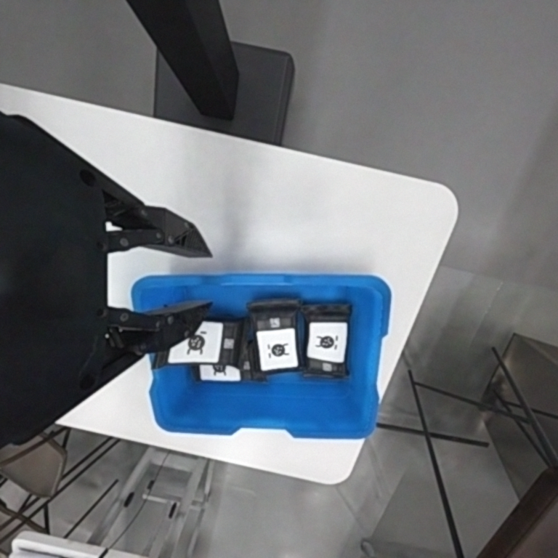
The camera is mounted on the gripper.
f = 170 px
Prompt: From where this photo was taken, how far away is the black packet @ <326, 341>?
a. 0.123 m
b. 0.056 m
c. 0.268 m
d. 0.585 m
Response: c.

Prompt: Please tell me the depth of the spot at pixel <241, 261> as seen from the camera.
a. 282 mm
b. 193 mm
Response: a.

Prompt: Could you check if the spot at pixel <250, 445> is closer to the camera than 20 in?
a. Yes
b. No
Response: a.

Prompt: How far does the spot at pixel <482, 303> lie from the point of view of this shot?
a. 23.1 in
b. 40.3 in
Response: b.

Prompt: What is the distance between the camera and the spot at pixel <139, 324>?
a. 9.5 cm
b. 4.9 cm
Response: a.

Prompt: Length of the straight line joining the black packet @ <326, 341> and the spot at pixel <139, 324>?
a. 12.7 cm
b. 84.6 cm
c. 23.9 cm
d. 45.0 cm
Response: c.

